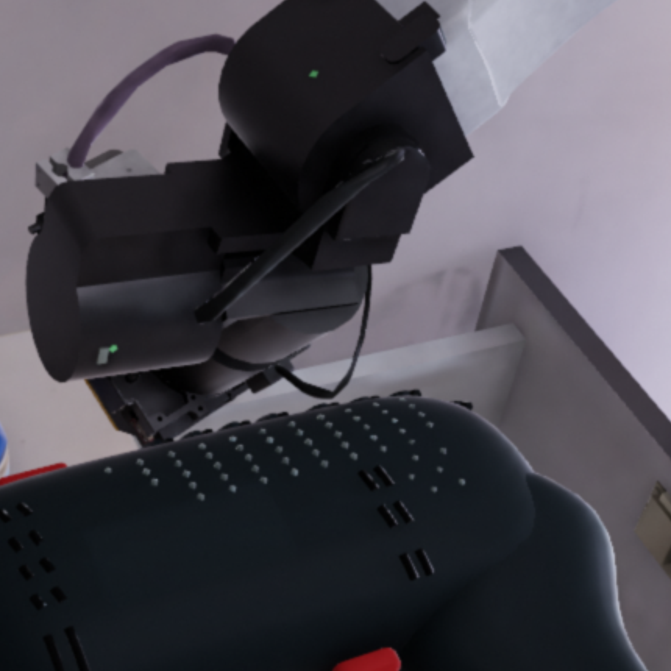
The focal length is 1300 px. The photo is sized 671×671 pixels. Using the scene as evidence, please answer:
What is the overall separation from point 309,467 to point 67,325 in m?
0.171

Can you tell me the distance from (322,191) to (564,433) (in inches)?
16.57

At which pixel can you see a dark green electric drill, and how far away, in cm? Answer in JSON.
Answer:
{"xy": [520, 670], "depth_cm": 31.3}

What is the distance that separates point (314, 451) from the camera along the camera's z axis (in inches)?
12.93

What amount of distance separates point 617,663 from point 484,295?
0.589 m

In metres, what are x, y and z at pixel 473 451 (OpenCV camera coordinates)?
(0.036, 0.031, 0.343)

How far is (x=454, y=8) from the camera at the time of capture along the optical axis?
45.3 cm

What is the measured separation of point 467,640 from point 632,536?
1.639 feet

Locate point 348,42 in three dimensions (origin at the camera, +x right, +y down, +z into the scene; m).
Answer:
(0.004, -0.100, 0.462)

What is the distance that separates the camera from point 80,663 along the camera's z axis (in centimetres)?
27.9

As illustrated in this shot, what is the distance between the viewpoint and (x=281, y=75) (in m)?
0.467

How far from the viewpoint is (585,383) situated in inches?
31.83

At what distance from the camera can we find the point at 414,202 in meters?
0.469

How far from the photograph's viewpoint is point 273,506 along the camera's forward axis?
0.315 m

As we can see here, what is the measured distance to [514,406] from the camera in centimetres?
88.9
